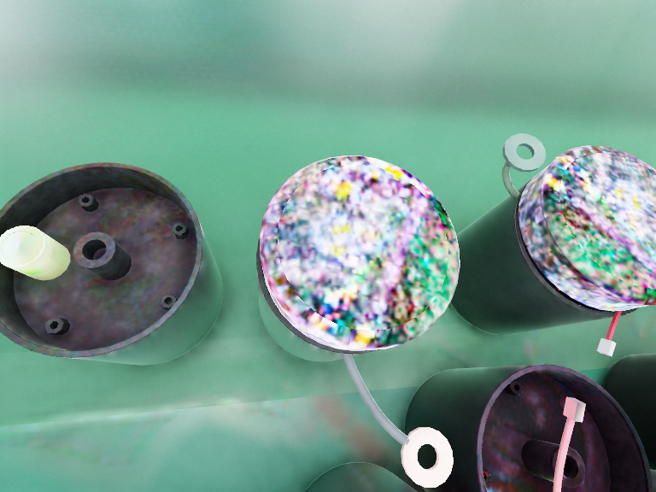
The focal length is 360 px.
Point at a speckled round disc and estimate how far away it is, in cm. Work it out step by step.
Pixel: (398, 276)
Opposite edges: (259, 253), (459, 253)
Apparent size = 459 − 259 = 200 px
Physical size ≈ 7.3 cm
Distance from the camera = focal length × physical size ÷ apparent size = 360 × 7.3 ÷ 200 = 13.1 cm
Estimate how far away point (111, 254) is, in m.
0.132
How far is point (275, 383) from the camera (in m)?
0.209
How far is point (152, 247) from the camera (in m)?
0.153
